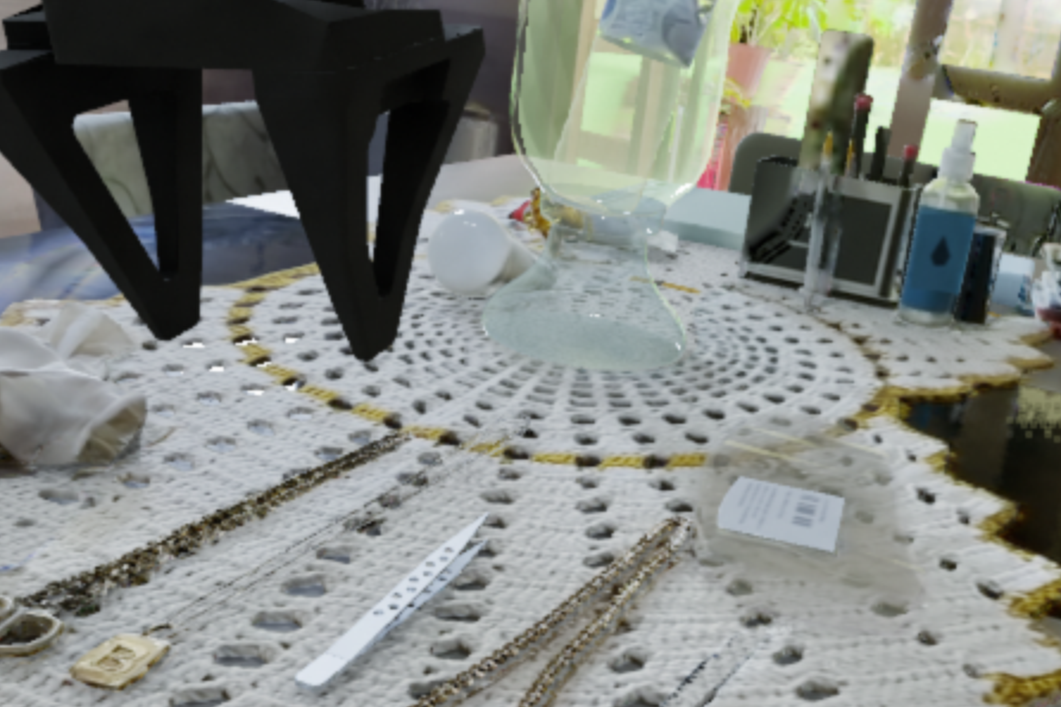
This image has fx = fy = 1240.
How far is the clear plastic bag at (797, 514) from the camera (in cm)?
60.8
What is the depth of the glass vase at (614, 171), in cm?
79.4
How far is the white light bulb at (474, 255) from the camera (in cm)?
89.8
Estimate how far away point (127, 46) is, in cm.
25.4
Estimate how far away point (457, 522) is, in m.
0.55
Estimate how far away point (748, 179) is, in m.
1.74
